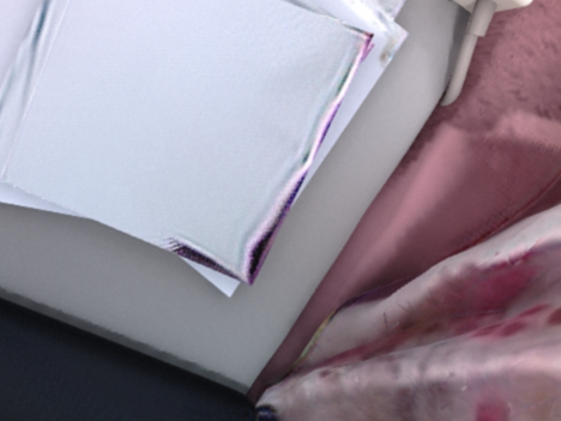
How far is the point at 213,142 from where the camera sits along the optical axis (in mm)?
245

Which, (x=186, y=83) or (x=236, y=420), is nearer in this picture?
(x=186, y=83)

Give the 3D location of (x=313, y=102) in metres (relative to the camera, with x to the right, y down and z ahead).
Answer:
(0.015, -0.051, 0.251)

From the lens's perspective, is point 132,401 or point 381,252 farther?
point 381,252

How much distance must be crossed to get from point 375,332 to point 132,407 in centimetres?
12.5

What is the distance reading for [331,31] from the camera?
24.8 cm

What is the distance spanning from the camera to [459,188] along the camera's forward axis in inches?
11.15

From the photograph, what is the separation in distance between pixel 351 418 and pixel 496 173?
5.86 inches

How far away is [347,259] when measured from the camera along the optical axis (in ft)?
0.937

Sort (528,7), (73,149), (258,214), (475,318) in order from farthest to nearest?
(528,7)
(258,214)
(73,149)
(475,318)

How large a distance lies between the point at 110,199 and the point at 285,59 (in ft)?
0.346

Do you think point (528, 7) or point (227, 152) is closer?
point (227, 152)

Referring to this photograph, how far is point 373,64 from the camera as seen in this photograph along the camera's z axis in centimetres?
26.5

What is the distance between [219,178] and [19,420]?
5.99 inches

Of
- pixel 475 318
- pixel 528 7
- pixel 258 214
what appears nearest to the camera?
pixel 475 318

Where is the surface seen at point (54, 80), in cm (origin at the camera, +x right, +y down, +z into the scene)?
(-10.2, -5.8, 22.8)

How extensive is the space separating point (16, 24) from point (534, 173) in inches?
10.64

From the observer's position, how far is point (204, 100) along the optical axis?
0.242 metres

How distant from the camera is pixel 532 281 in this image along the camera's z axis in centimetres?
20.2

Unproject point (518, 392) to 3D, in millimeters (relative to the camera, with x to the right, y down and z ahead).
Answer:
(74, 57, 169)

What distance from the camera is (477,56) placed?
0.283 m

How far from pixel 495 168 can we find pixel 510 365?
14.3cm

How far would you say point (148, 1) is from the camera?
231mm
